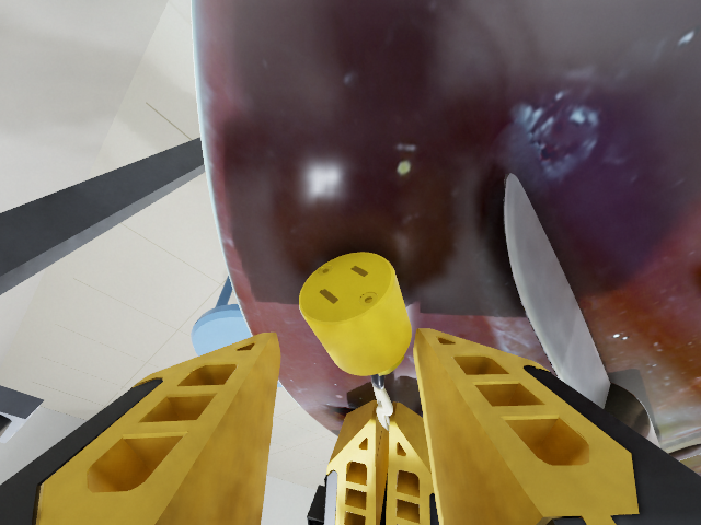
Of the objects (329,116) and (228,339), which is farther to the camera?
(228,339)

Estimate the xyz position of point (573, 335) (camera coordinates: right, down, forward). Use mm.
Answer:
(83, 27, 93)

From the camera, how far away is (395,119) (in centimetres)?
6.5

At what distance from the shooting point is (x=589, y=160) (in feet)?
0.22

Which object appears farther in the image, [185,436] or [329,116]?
[329,116]

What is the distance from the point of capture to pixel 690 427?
0.15 m

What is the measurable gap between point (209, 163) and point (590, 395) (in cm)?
17.2

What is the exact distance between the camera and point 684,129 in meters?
0.06

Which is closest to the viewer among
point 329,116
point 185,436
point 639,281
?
point 185,436

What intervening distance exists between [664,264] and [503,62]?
9.2cm

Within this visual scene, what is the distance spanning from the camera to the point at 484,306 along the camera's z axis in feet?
0.34

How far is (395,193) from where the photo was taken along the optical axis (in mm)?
77

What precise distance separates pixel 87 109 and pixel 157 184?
1.272ft

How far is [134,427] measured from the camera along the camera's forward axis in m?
0.05

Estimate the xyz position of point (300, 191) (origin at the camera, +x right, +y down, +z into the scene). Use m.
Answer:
(-0.015, -0.022, 0.079)

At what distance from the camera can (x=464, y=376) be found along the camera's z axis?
0.06 metres

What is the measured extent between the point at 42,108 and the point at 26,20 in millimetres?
167

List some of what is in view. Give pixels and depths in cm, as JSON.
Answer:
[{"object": "large knife", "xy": [566, 336], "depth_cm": 9.0}, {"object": "yellow electrical connector", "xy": [341, 302], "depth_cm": 7.2}]
